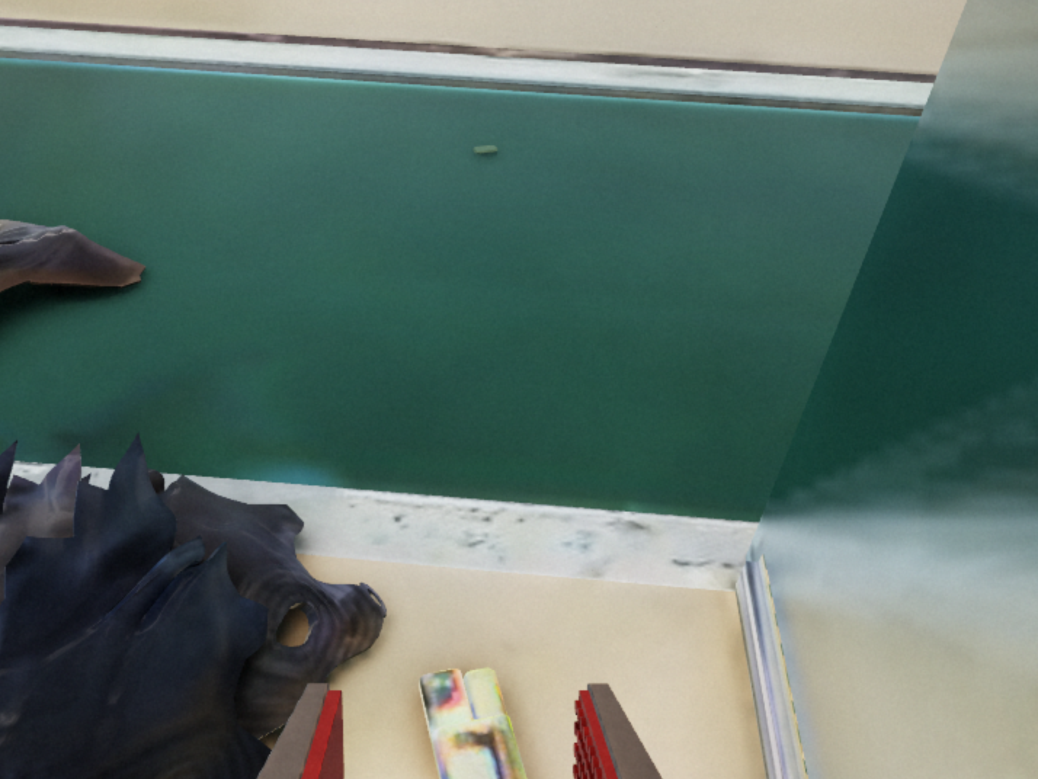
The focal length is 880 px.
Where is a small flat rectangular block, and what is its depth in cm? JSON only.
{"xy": [471, 721], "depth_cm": 27.6}
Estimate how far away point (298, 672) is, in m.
0.289
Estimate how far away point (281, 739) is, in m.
0.171
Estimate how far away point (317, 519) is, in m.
0.347
